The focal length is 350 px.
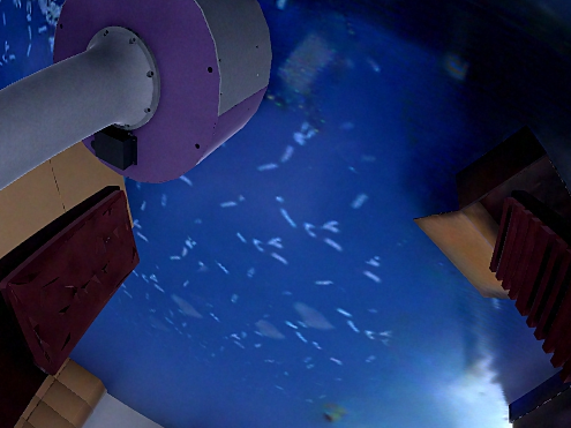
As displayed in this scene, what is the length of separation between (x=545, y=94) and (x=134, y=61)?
946 mm

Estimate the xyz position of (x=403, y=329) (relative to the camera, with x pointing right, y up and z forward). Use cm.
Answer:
(46.3, -46.0, 128.4)

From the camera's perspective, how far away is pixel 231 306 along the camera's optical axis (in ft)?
5.224

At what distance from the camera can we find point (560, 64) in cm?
59.9

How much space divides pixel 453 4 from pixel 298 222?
2.647 ft

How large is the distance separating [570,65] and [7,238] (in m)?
1.629

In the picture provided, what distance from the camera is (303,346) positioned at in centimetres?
158.3

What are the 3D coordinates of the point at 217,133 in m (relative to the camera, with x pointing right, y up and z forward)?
(-0.148, 0.173, 0.734)

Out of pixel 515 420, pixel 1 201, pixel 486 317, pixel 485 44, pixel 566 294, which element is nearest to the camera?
pixel 566 294

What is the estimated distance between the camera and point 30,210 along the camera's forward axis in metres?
0.933

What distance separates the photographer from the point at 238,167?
112.5 cm

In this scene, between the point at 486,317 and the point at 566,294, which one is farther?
the point at 486,317

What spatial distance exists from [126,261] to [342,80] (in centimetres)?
86.4

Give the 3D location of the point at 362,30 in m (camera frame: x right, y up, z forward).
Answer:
(0.179, 0.447, 0.756)

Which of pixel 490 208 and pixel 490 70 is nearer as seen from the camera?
pixel 490 70

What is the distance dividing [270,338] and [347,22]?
1.409 m

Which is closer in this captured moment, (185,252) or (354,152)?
(354,152)

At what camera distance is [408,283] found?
1142 mm

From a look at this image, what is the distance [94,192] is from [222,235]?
0.537 m

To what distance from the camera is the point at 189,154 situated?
763 mm

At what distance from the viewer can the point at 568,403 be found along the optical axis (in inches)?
38.17

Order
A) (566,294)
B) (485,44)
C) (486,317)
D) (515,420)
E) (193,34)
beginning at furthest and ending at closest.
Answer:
(515,420) > (486,317) > (485,44) > (193,34) > (566,294)

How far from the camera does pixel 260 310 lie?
153.1 centimetres
